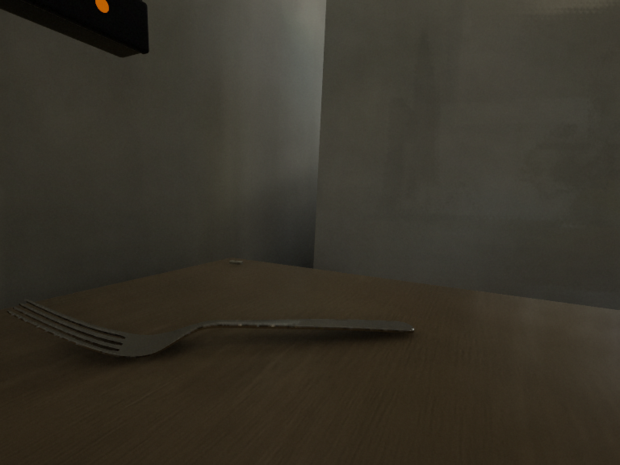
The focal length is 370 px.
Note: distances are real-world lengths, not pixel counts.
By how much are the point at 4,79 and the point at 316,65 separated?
591 mm

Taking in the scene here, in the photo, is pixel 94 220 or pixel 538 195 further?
pixel 538 195

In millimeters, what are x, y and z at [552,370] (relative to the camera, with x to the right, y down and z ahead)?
(113, 64, 173)

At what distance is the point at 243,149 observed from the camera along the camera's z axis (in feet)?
1.824

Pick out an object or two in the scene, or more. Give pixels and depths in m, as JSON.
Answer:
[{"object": "fork", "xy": [138, 341], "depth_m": 0.179}]

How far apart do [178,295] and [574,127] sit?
48.3cm

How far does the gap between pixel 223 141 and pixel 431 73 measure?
0.300 m

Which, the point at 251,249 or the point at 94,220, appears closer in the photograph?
the point at 94,220

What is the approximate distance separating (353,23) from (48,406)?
0.574m

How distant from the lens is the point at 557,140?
454 millimetres

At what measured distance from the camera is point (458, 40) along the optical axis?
19.23 inches

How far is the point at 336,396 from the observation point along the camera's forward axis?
14.2 centimetres

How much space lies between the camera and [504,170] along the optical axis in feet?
1.573

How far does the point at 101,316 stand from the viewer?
0.217 m

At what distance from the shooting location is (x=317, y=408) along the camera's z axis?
0.133 metres

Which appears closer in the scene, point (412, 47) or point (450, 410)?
point (450, 410)

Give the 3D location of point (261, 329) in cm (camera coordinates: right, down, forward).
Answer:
(-2.7, 5.5, 20.7)

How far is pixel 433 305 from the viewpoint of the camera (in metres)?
0.270
